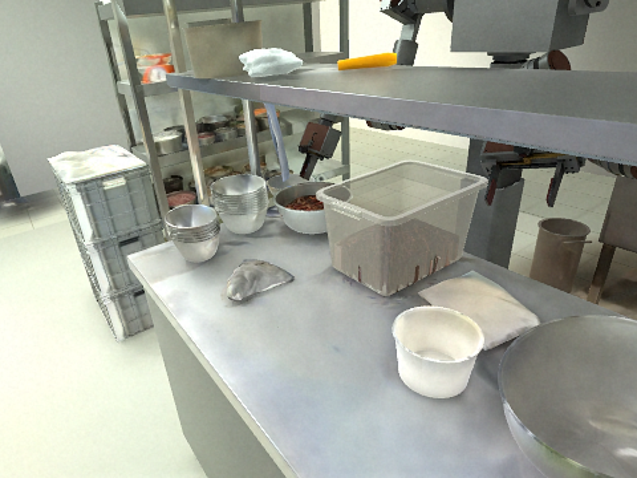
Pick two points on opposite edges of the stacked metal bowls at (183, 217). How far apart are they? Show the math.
Real size ≈ 14.2 cm
Edges: (164, 217), (216, 217)
Size in pixels = 216 − 164 = 52 px
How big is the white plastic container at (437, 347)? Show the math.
Real size ≈ 15.7 cm
Edges: (414, 391), (449, 308)
Size in pixels = √((449 − 414)² + (391 − 308)²) = 90 px
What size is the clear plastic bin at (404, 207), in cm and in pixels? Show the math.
Real size ≈ 34.6 cm
Edges: (330, 250), (476, 200)
Size in pixels = √((476 − 330)² + (250 − 200)²) = 154 px
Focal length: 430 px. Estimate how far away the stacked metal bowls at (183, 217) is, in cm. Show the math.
Distance from the camera = focal length × real size / size in pixels = 430 × 14.2 / 52 = 117.4 cm
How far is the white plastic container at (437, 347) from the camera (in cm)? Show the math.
Distance from the camera = focal length × real size / size in pixels = 430 × 15.7 / 90 = 75.0 cm
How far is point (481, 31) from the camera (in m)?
1.18
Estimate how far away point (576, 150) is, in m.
0.37
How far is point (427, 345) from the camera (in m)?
0.79
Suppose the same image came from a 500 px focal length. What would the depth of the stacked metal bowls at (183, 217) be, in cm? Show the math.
Distance from the camera = focal length × real size / size in pixels = 500 × 14.2 / 52 = 136.5 cm
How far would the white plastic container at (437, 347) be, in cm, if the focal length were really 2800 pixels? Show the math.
Distance from the camera = focal length × real size / size in pixels = 2800 × 15.7 / 90 = 488.4 cm
